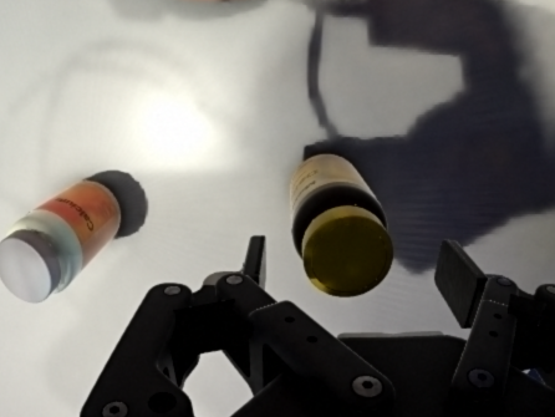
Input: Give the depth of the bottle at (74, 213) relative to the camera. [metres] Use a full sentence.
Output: The bottle at (74, 213) is at a depth of 0.211 m.
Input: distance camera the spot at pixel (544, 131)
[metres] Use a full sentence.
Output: The distance between the lens and the spot at pixel (544, 131) is 0.239 m.
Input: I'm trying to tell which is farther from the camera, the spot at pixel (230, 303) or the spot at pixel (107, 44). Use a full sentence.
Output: Depth comparison of the spot at pixel (230, 303) and the spot at pixel (107, 44): the farther is the spot at pixel (107, 44).
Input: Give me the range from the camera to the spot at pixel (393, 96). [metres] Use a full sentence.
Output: From the viewpoint of this photo, the spot at pixel (393, 96) is 0.238 m away.
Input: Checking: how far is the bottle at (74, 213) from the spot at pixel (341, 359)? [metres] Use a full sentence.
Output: The bottle at (74, 213) and the spot at pixel (341, 359) sit about 0.197 m from each other.
